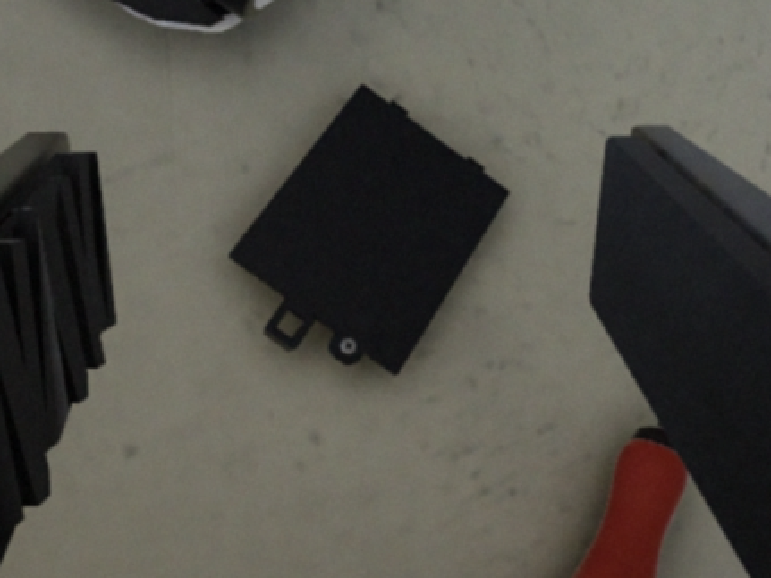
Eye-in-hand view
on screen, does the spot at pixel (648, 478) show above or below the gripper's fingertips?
In the photo, the spot at pixel (648, 478) is below the gripper's fingertips.
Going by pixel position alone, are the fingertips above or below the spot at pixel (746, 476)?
The fingertips appear above the spot at pixel (746, 476) in the picture.
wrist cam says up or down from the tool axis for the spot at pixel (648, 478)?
Down, toward the spot at pixel (648, 478).
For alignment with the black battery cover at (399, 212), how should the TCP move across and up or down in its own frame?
Move 0.012 m to the right and 0.039 m down.
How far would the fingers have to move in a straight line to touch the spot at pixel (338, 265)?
0.100 m from the fingertips.
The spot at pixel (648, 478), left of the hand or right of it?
Right, as far as I can tell.
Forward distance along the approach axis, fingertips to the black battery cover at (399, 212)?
About 0.099 m along the axis.
